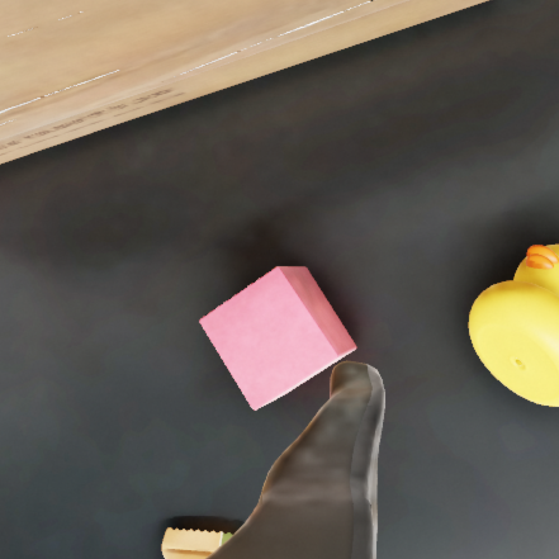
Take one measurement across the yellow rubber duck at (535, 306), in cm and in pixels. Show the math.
True span ≈ 5.3 cm
Edges: (534, 401), (536, 244)
Span in the image = √((536 − 534)² + (401 − 244)²) = 157 px
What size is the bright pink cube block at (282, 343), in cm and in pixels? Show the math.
True span ≈ 3.7 cm
Edges: (247, 287), (306, 381)
Span in the image = √((306 − 247)² + (381 − 287)²) = 111 px
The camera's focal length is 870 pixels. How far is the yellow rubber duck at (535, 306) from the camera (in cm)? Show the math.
Distance from the camera = focal length × true span / span in the image = 870 × 5.3 / 157 = 29.4 cm
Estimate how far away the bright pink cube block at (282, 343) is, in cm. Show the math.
Distance from the camera = focal length × true span / span in the image = 870 × 3.7 / 111 = 29.0 cm
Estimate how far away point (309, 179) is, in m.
0.323
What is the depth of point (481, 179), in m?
0.309
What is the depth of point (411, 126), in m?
0.313
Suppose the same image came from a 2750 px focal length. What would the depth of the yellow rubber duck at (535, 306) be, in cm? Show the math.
Distance from the camera = focal length × true span / span in the image = 2750 × 5.3 / 157 = 92.8 cm
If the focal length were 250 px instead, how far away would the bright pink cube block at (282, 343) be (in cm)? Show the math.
Distance from the camera = focal length × true span / span in the image = 250 × 3.7 / 111 = 8.3 cm
